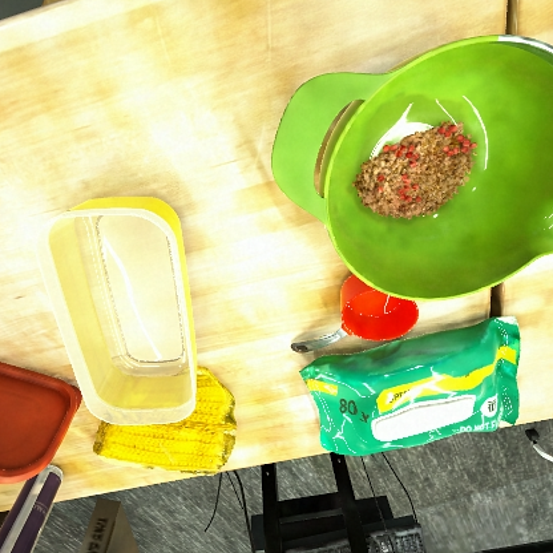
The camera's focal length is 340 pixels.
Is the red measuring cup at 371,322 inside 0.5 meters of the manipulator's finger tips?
Yes
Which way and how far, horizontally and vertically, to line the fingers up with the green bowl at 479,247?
Right: 0.203 meters, up: 0.029 meters
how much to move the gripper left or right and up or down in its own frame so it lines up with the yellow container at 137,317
Left: 0.125 meters, down: 0.068 meters
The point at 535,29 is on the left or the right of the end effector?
Right
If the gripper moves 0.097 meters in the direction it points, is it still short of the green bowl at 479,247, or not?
Yes
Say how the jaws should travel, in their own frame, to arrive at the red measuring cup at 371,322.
Right: 0.137 meters, down: 0.072 meters, forward: 0.272 meters
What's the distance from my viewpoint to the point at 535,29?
0.275 meters
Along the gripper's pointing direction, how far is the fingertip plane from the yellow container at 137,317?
0.277 meters
